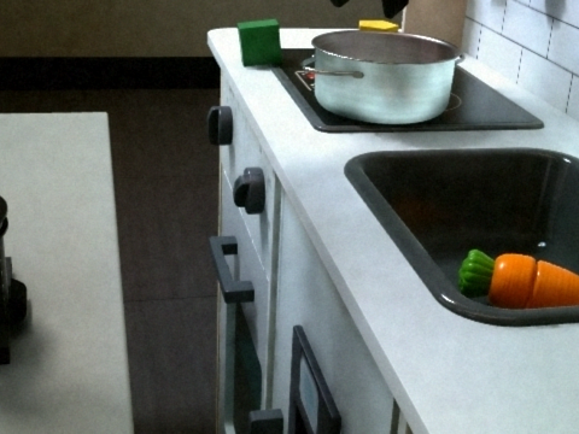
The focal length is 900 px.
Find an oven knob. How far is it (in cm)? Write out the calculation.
Pixel: (253, 189)
Opposite edges: (249, 167), (249, 214)
Span in the image = 214 - 167 = 47 px
Actual span ≈ 3.8 cm
Depth = focal length · actual span / span in the image = 900 · 3.8 / 47 = 72.8 cm
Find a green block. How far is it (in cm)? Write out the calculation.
Pixel: (263, 45)
Opposite edges: (257, 20), (262, 64)
Span in the image = √((262 - 257)² + (64 - 20)²) = 44 px
Actual span ≈ 4.2 cm
Depth = focal length · actual span / span in the image = 900 · 4.2 / 44 = 85.9 cm
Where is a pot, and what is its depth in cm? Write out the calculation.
Pixel: (357, 83)
Opposite edges: (301, 69), (451, 83)
Span in the image = √((451 - 301)² + (83 - 69)²) = 151 px
Actual span ≈ 12.0 cm
Depth = focal length · actual span / span in the image = 900 · 12.0 / 151 = 71.5 cm
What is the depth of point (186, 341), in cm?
145.1
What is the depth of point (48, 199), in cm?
83.7
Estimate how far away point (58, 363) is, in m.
0.587
